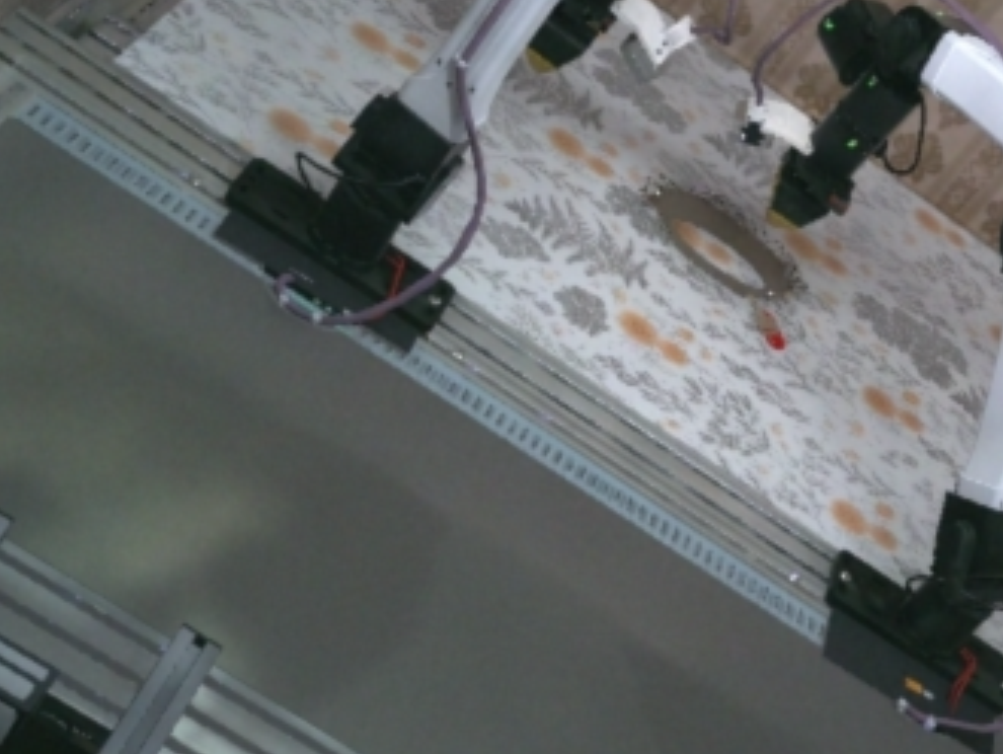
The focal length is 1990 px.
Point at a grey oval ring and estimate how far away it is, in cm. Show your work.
Position in the image: (770, 269)
Edge pixels: (647, 180), (790, 294)
Size in the image = sqrt((790 - 647)^2 + (294 - 180)^2) = 183 px
True size ≈ 18.5 cm
Distance = focal length * true size / size in the image = 1990 * 18.5 / 183 = 201.2 cm
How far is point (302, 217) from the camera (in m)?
1.645
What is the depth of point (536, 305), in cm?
177.7
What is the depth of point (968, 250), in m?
2.346
